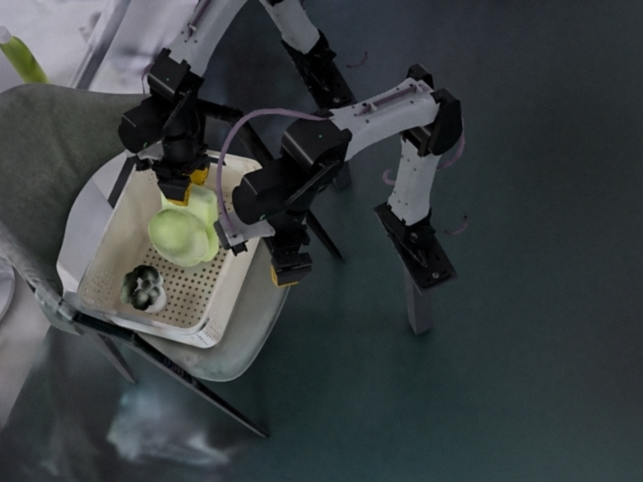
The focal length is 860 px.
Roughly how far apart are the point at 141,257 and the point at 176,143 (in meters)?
0.312

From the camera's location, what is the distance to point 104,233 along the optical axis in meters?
1.635

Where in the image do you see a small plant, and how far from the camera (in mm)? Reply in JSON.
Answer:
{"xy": [133, 289], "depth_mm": 1624}

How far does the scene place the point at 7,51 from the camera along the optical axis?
197.3 cm

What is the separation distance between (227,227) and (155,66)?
0.385 m

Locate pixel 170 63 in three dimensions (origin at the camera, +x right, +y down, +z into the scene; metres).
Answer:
(-0.257, -0.303, 1.472)

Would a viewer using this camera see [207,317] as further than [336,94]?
No

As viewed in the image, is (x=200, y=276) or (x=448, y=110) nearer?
(x=448, y=110)

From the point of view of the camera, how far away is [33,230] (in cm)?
162.6

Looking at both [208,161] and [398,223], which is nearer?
[398,223]

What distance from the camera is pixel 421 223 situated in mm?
1537

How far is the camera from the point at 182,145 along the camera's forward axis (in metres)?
1.559

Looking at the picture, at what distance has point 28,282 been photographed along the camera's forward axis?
153.6 centimetres

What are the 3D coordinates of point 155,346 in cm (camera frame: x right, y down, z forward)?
(-32.1, 20.3, 167.5)

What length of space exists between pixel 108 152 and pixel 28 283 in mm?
341

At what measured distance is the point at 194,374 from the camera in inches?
65.93

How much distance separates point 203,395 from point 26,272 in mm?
438

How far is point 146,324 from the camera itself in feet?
5.062
